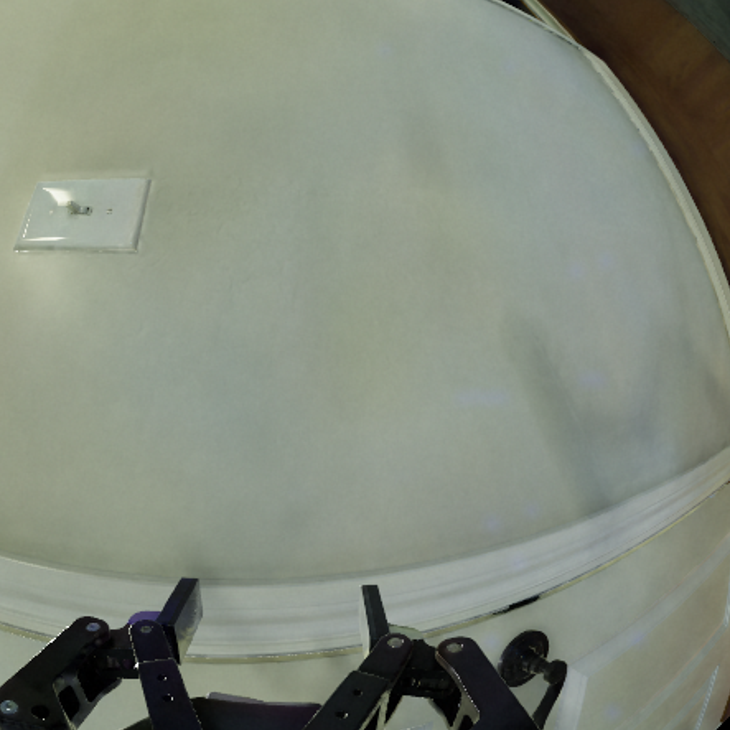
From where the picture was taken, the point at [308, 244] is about 13 inches away.
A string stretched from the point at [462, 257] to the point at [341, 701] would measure 15 inches.
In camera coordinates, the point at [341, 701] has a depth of 3 inches.
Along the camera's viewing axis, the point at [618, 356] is 18 inches out.
